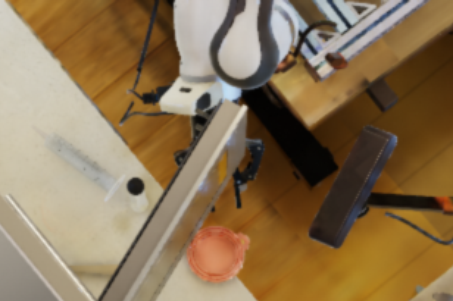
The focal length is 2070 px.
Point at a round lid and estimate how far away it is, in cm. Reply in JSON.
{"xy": [213, 262], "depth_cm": 337.0}
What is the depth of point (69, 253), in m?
3.404
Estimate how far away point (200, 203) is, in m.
2.712
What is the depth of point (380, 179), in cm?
427.8
